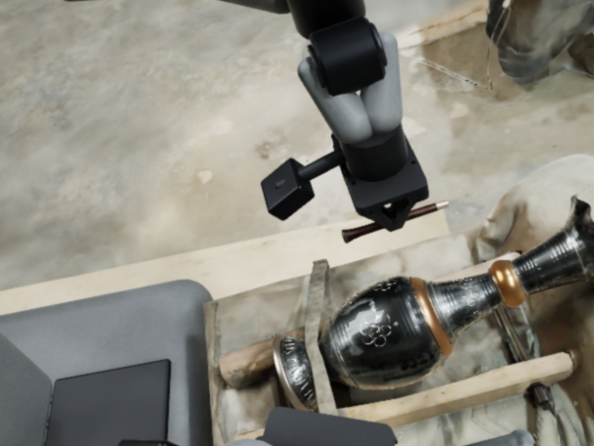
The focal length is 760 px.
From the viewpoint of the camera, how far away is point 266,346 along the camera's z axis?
765mm

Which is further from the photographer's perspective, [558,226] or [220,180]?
[220,180]

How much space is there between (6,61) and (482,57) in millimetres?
1082

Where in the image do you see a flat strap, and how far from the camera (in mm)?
(321,382), 678 mm

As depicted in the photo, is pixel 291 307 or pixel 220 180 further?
pixel 220 180

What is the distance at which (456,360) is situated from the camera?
0.733 meters

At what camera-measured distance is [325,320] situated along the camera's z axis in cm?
76.7

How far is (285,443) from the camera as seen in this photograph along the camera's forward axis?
326mm

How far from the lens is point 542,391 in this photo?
2.229 feet

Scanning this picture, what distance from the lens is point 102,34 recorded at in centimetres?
174.3

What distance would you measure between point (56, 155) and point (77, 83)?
0.211 meters

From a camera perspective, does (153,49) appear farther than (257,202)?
Yes

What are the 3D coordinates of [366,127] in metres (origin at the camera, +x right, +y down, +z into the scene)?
(0.059, -0.080, 0.637)

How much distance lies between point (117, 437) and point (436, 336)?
41.6 cm

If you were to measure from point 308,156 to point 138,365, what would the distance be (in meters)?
0.554

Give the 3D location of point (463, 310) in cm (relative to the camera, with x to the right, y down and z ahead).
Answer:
(14.5, 7.6, 65.9)

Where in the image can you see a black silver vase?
(408, 329)

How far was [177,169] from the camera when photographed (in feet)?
4.616

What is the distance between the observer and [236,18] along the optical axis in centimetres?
165.7
